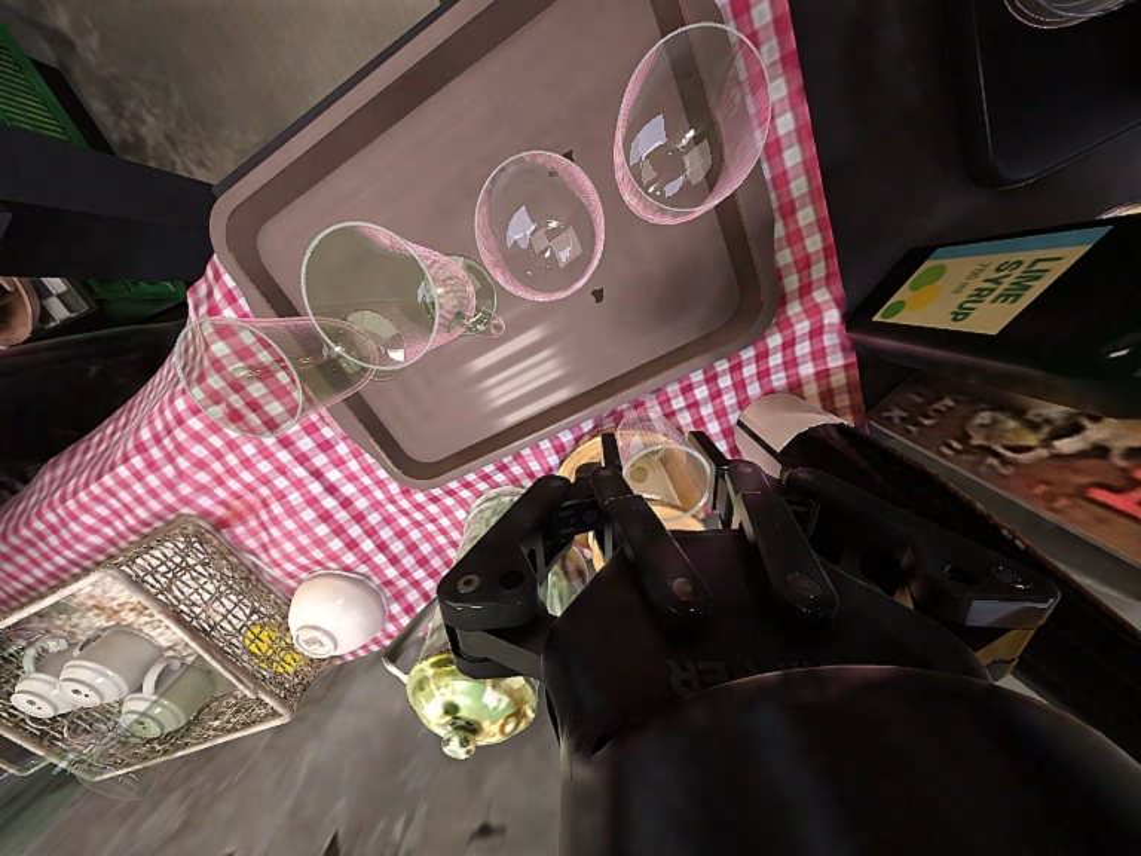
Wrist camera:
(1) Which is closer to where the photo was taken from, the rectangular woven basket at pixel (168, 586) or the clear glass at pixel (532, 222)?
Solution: The clear glass.
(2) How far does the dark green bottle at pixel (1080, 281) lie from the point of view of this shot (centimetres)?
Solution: 16.7 centimetres.
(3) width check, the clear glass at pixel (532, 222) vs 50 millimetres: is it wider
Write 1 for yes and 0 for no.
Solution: 1
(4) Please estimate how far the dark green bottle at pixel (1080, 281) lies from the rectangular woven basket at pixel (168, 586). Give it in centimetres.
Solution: 72.6 centimetres.
